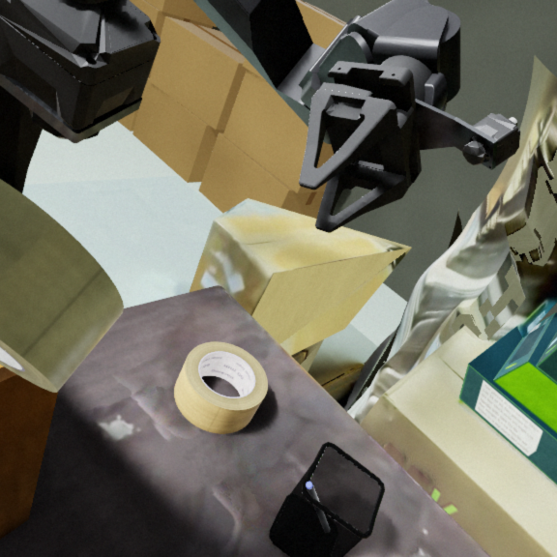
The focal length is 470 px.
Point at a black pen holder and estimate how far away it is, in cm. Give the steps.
Position in the image: (355, 501)
Edge pixels: (294, 488), (366, 538)
Apparent size = √((366 - 294)² + (538 - 488)²) = 88 px
True size ≈ 9.2 cm
Distance from the camera = focal length · true size / apparent size = 470 · 9.2 / 88 = 49.1 cm
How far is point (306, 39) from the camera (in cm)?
65.9
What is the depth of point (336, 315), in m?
1.412
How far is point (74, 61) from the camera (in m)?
0.093
